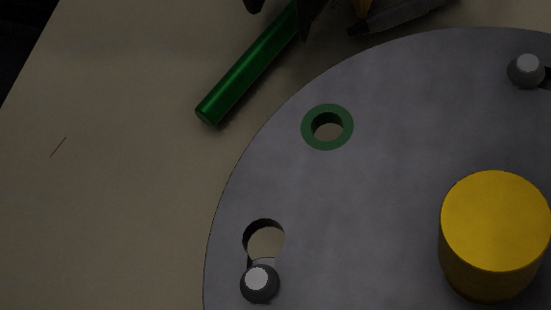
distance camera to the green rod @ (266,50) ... 34.1 cm
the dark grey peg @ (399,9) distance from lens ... 33.9 cm
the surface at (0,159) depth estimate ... 35.3 cm
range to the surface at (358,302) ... 17.2 cm
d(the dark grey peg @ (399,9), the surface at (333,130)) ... 6.5 cm
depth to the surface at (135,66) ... 36.4 cm
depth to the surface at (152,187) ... 33.2 cm
